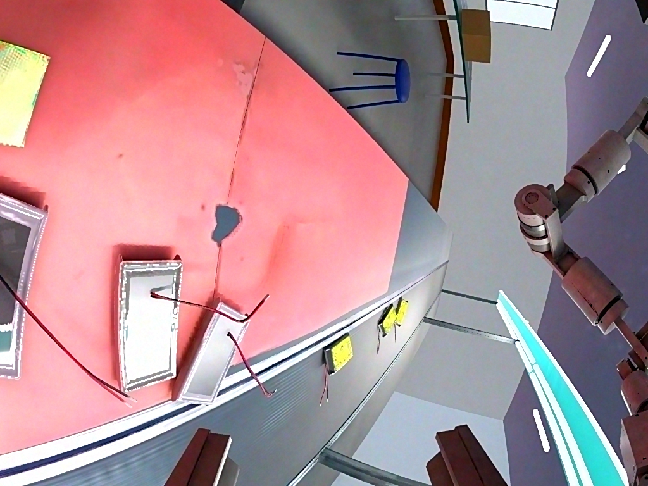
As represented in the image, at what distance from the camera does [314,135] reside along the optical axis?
1.305 ft

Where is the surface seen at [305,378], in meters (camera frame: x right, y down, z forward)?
(-0.036, 0.260, 0.546)

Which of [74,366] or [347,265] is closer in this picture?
[74,366]

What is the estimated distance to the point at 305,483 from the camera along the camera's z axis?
0.696 m

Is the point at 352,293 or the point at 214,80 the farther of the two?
the point at 352,293

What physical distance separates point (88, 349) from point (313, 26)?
1.906 meters

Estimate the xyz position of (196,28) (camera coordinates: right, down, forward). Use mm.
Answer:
(-107, -180, 197)

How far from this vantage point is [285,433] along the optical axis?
20.32 inches

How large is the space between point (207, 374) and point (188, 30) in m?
0.321

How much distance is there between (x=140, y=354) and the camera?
203 millimetres

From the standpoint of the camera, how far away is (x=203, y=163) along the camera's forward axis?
0.248m

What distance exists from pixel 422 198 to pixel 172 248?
3.743 ft

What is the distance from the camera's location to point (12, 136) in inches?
3.99

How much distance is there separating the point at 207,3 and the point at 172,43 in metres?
0.056

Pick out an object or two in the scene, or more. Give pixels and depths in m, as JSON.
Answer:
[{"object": "yellow battery pack", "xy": [342, 356], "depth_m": 0.623}, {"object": "yellow rectangular module", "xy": [388, 314], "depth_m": 0.995}, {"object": "silver-framed rectangular module", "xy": [142, 341], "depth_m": 0.204}]

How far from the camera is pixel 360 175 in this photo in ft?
1.869

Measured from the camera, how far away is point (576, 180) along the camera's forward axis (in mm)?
393

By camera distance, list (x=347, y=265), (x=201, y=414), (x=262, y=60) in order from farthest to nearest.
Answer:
(x=347, y=265) > (x=201, y=414) > (x=262, y=60)
